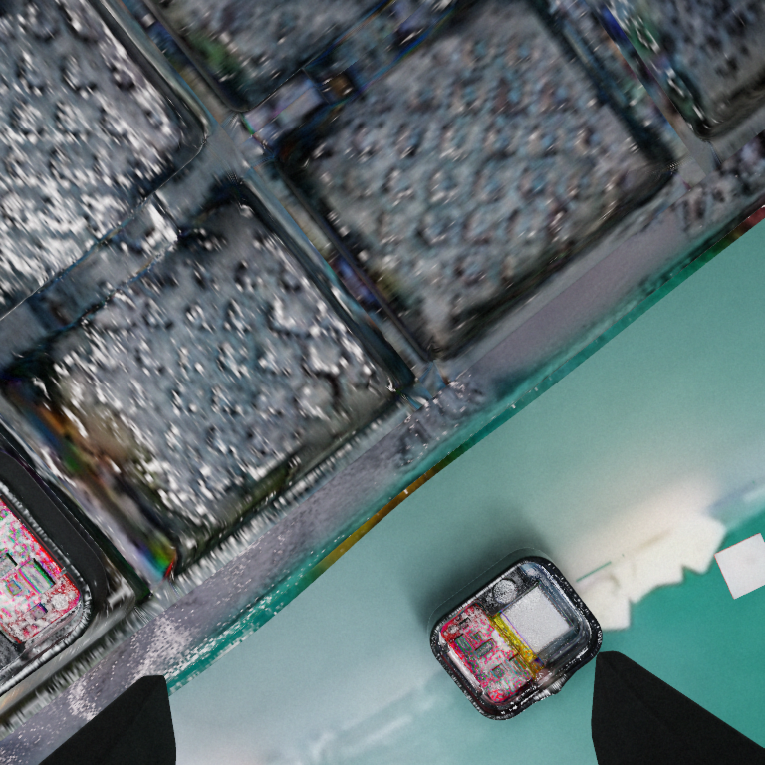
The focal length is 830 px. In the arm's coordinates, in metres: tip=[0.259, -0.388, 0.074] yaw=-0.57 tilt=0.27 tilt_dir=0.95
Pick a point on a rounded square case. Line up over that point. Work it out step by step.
Rounded square case: at (501, 643)
Where the gripper would land: (363, 482)
Error right in the picture: about 0.039 m
Error up in the picture: about -0.049 m
Picture right, in the arm's axes = (cos(yaw), sin(yaw)) = (cos(-0.57), sin(-0.57)) = (0.842, -0.540)
Picture up, in the arm's axes = (-sin(yaw), cos(yaw)) = (0.540, 0.842)
Move = error right * picture right + error up * picture up = 0.039 * (0.842, -0.540) + (-0.049) * (0.540, 0.842) = (0.006, -0.062) m
Target = tip + move = (0.259, -0.388) + (0.006, -0.062) = (0.265, -0.450) m
Distance to move = sqrt(0.006^2 + (-0.062)^2) = 0.062 m
Lined up already (within 0.02 m)? 0.062 >= 0.02, so no
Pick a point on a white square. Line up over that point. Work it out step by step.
White square: at (739, 560)
Where the gripper would land: (363, 482)
Error right in the picture: about 0.113 m
Error up in the picture: about -0.030 m
Picture right, in the arm's axes = (cos(yaw), sin(yaw)) = (cos(-0.57), sin(-0.57)) = (0.842, -0.540)
Picture up, in the arm's axes = (-sin(yaw), cos(yaw)) = (0.540, 0.842)
Move = error right * picture right + error up * picture up = 0.113 * (0.842, -0.540) + (-0.030) * (0.540, 0.842) = (0.079, -0.086) m
Target = tip + move = (0.259, -0.388) + (0.079, -0.086) = (0.338, -0.474) m
Distance to move = sqrt(0.079^2 + (-0.086)^2) = 0.117 m
Lined up already (within 0.02 m)? 0.117 >= 0.02, so no
